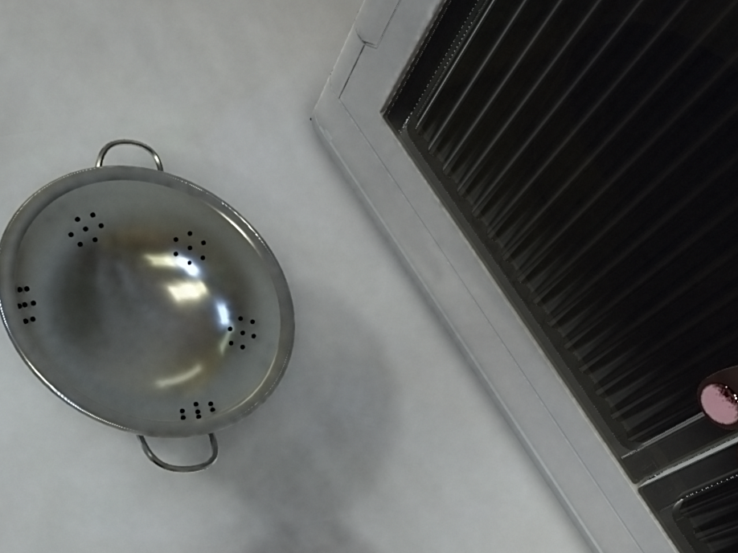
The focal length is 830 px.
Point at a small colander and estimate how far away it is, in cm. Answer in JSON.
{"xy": [147, 317], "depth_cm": 31.3}
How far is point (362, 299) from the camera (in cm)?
38.6
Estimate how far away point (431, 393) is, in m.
0.38
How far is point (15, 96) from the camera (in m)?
0.36
